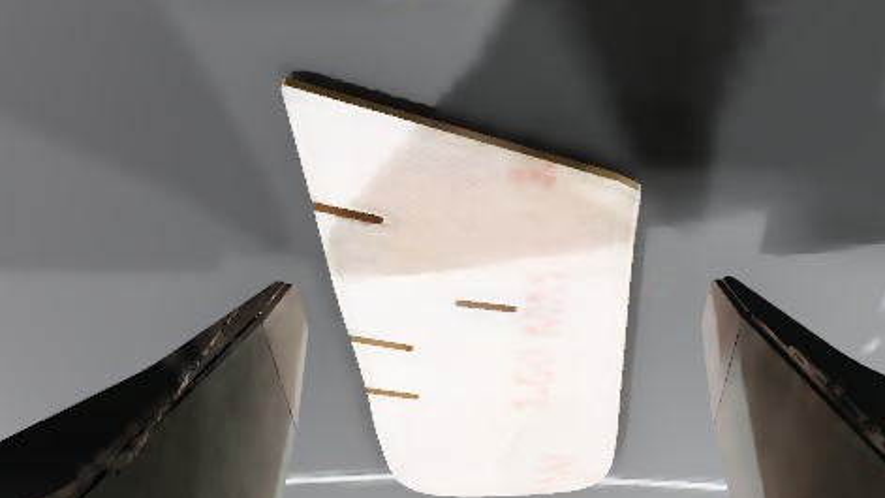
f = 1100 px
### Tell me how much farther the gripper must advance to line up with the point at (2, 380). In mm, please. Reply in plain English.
Estimated 8 mm.

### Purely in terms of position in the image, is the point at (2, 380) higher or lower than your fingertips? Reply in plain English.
In the image, the point at (2, 380) appears lower than the fingertips.

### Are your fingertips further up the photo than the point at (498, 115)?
No.

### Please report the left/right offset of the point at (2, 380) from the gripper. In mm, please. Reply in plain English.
Around 81 mm to the left.

